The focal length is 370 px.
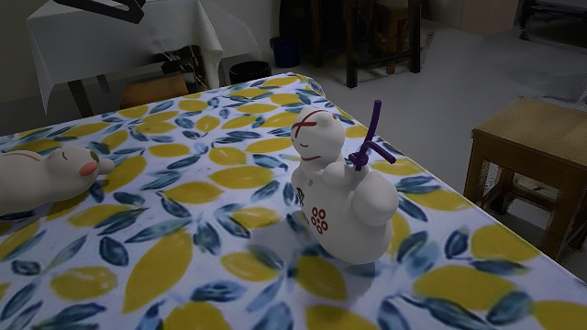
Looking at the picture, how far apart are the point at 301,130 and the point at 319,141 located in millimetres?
17

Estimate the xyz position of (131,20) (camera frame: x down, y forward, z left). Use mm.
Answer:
(-157, 398, 176)

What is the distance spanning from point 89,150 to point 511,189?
1369mm

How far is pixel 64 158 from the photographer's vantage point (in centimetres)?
37.8

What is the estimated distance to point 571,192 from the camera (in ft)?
2.96

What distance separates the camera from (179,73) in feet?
5.47

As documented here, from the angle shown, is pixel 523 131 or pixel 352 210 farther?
pixel 523 131

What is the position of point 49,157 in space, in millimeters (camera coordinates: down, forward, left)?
(-8, 380, 253)

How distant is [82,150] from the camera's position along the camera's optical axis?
0.39 meters

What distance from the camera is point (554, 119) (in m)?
1.06

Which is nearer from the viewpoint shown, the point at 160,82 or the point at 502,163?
the point at 502,163

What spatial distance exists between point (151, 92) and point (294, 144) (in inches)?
54.21

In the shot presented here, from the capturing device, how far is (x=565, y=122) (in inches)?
40.97

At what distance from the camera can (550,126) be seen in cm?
103.1

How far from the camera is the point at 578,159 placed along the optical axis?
88.9cm

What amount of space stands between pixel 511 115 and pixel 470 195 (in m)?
0.27

